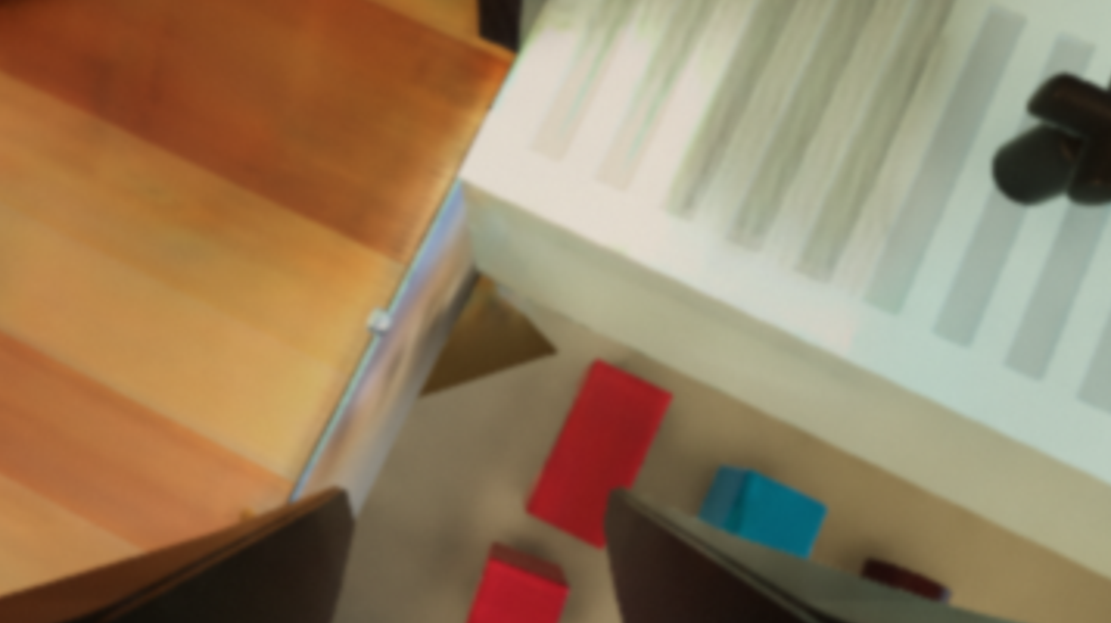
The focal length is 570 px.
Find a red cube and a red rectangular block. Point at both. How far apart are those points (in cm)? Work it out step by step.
Red cube: pixel (533, 608), depth ~ 19.2 cm
Red rectangular block: pixel (574, 465), depth ~ 19.8 cm
Difference in the image plane ~ 4.9 cm
Depth difference = 19.8 - 19.2 = 0.6 cm
Straight-line distance = sqrt(difference in the image plane**2 + depth difference**2) = sqrt(4.9**2 + 0.6**2) = 4.9 cm
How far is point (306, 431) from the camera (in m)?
0.139
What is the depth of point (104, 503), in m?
0.139
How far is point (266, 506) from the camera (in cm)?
13.8
